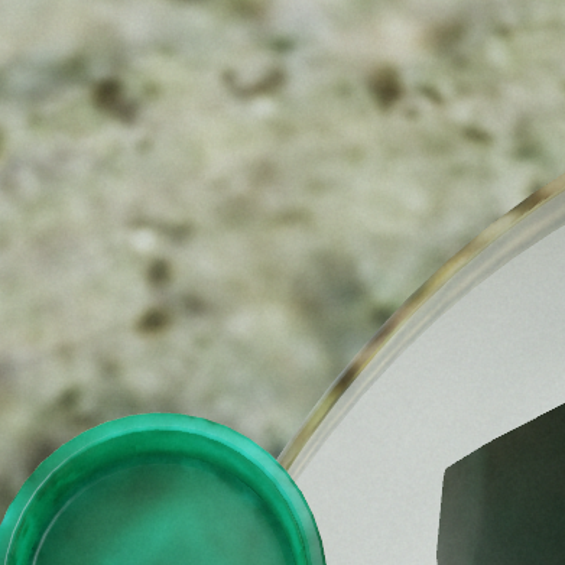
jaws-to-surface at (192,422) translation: right 2 mm / up 6 mm / forward 7 mm
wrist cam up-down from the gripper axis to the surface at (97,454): up 2 mm
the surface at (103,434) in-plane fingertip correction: left 7 mm / up 5 mm
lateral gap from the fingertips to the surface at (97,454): left 8 mm
